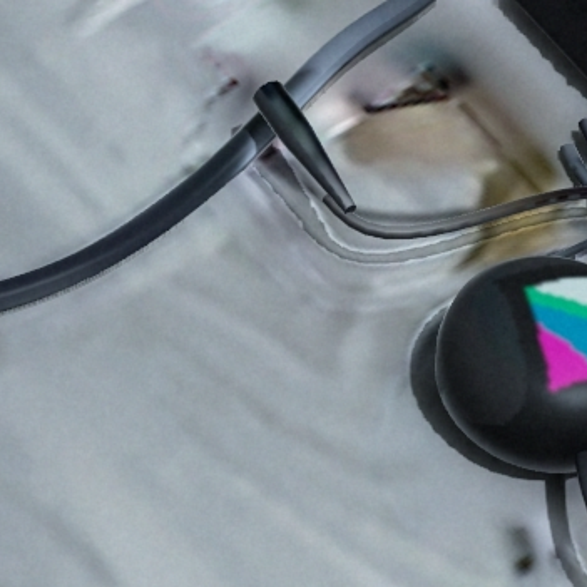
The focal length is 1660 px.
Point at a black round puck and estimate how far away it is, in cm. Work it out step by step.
Pixel: (527, 400)
Opposite edges: (515, 464), (583, 262)
Span in pixels = √((583 - 515)² + (464 - 262)²) = 213 px
Real span ≈ 5.2 cm
Distance from the camera = focal length · real span / span in pixels = 1660 · 5.2 / 213 = 40.5 cm
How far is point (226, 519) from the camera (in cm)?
37.6
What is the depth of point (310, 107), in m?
0.444
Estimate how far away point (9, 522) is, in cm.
36.5
